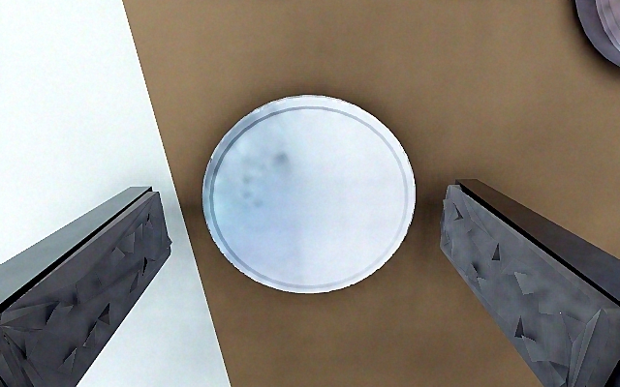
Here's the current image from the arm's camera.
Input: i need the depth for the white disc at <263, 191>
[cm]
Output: 7.5 centimetres
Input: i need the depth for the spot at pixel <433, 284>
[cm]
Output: 9.3 centimetres
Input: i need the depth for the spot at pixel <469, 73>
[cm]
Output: 7.3 centimetres
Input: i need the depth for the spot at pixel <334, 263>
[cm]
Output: 8.3 centimetres
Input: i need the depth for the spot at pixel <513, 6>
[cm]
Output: 6.8 centimetres
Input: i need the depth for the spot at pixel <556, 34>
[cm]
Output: 7.0 centimetres
